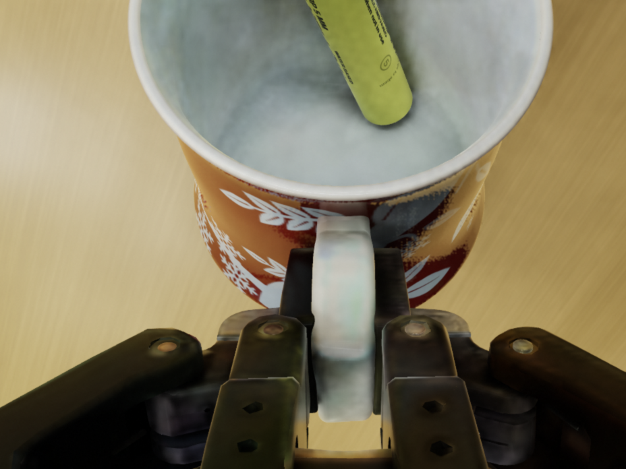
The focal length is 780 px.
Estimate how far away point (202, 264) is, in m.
0.338
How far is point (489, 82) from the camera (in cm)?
20.5
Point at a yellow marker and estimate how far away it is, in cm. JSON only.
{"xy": [351, 50], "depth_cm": 21.7}
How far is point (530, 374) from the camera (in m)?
0.127
